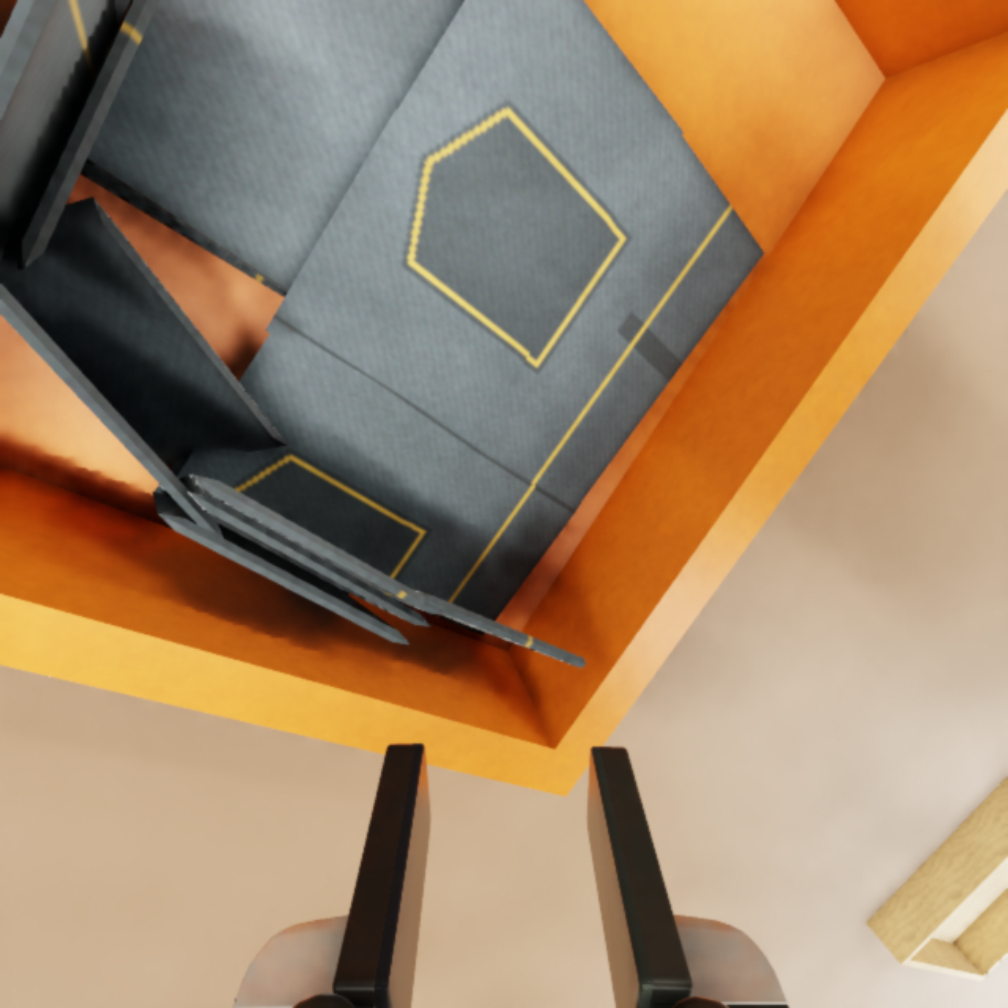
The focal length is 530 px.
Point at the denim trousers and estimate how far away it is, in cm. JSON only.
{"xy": [471, 309], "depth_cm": 20.2}
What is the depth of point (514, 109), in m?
0.182
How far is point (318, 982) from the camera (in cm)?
6.8
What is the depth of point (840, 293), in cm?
20.1
